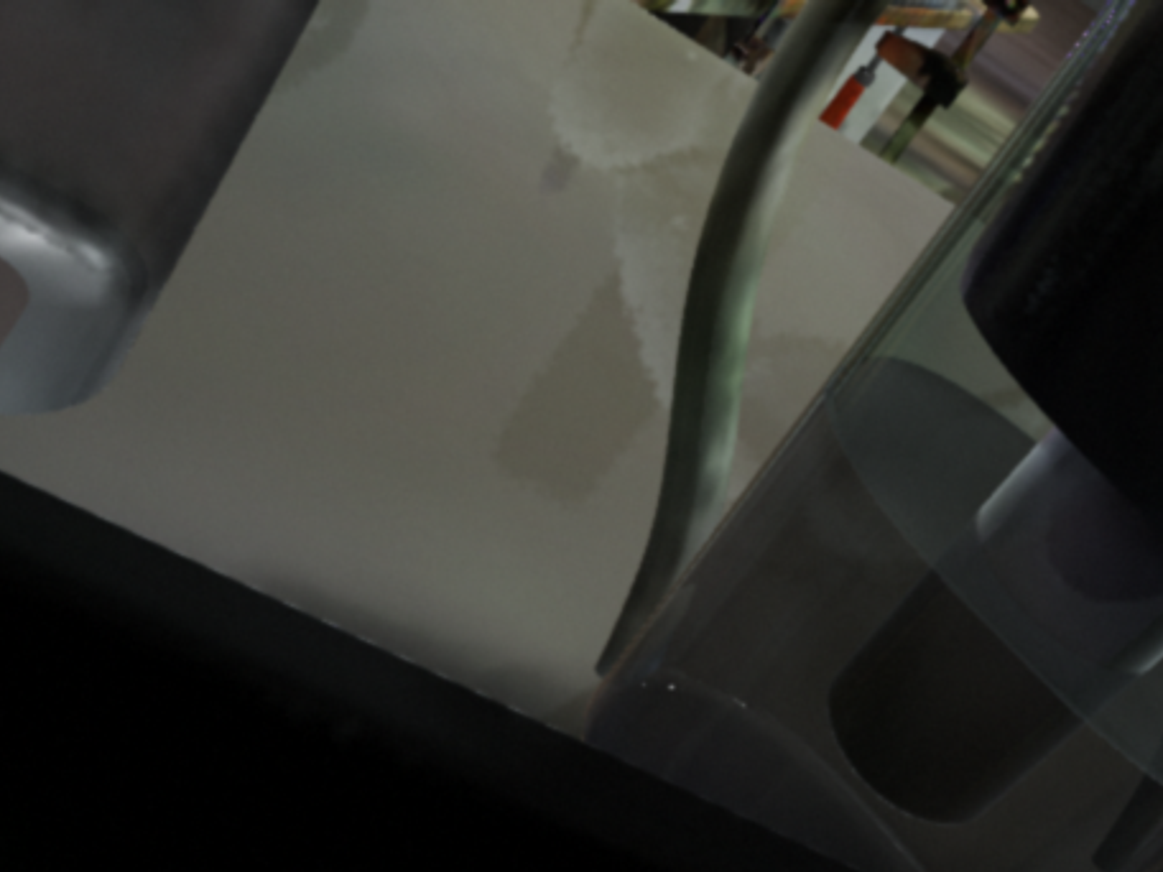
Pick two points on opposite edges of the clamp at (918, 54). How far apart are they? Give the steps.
Physical size ≈ 8.7 cm
Edges: (887, 30), (961, 89)
Apparent size = √((961 − 887)² + (89 − 30)²) = 95 px
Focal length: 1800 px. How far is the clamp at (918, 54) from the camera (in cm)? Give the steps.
Depth = focal length × physical size / apparent size = 1800 × 8.7 / 95 = 164.8 cm
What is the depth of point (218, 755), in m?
0.291
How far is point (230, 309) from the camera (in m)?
0.526
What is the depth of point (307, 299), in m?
0.551
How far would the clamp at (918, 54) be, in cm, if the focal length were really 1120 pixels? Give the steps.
Depth = focal length × physical size / apparent size = 1120 × 8.7 / 95 = 102.6 cm
